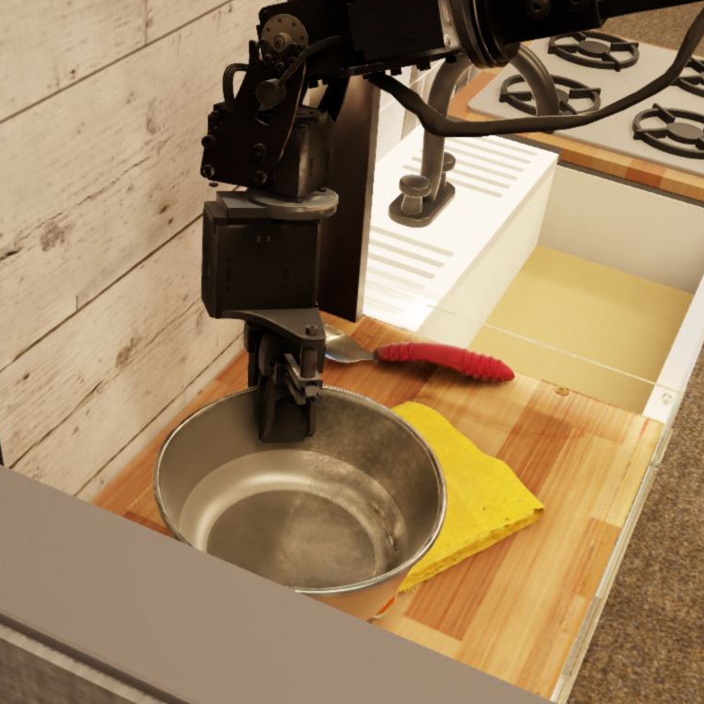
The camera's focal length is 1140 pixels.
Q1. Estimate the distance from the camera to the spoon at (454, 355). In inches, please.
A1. 27.1

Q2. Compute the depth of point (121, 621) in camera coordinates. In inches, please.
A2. 8.1

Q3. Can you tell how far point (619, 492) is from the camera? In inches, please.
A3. 24.7

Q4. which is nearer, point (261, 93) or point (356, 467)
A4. point (261, 93)

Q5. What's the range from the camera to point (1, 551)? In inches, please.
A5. 8.4

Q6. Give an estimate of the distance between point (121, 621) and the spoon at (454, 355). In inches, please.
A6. 19.6

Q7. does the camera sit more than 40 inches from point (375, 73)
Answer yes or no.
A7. no

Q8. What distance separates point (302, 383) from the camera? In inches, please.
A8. 17.8

